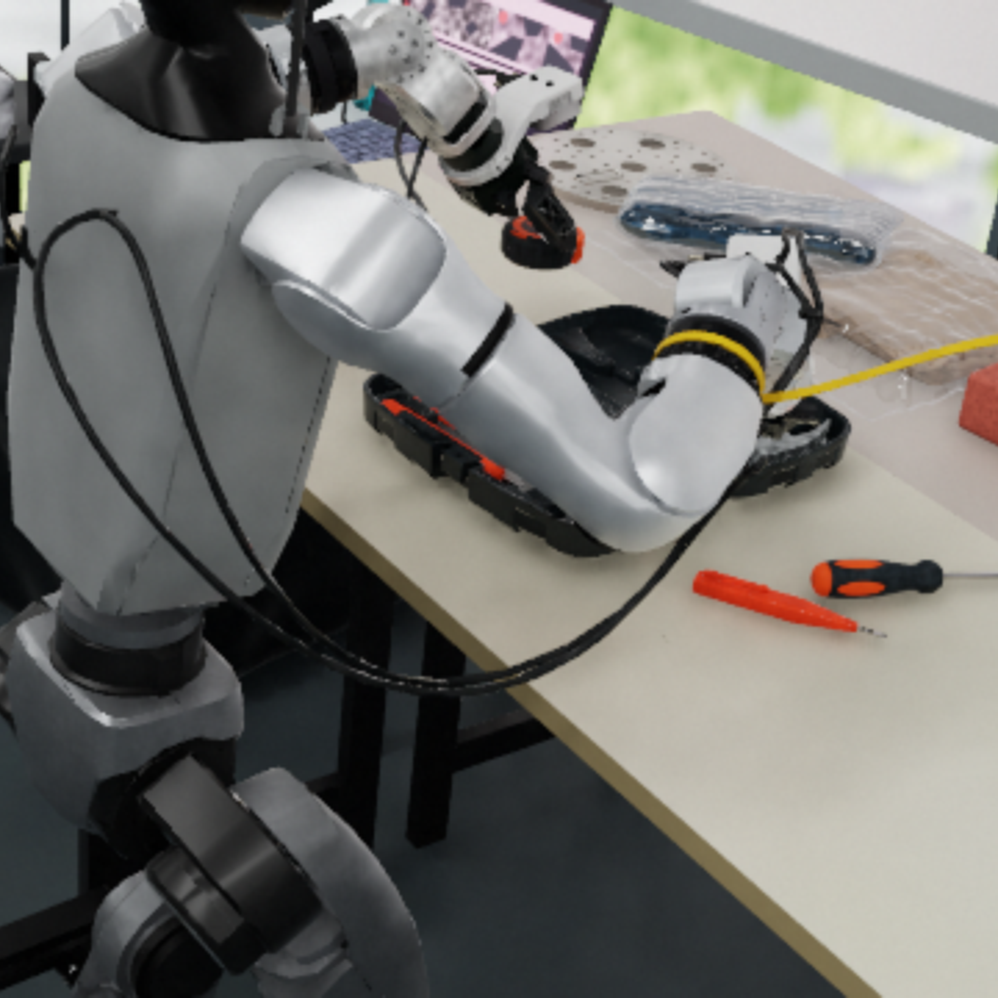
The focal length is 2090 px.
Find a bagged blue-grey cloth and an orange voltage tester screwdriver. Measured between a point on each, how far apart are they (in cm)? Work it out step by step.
Bagged blue-grey cloth: pixel (827, 234), depth ≈ 174.9 cm
Orange voltage tester screwdriver: pixel (730, 591), depth ≈ 132.0 cm
Offset in the image plane ≈ 30.7 cm
Depth offset = 174.9 − 132.0 = 42.9 cm
Straight-line distance = √(offset in the image plane² + depth offset²) = √(30.7² + 42.9²) = 52.8 cm
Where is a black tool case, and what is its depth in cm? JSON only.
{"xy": [536, 514], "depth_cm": 134.3}
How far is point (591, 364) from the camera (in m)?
1.561
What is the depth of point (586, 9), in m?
2.207
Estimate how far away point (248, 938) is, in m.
1.232
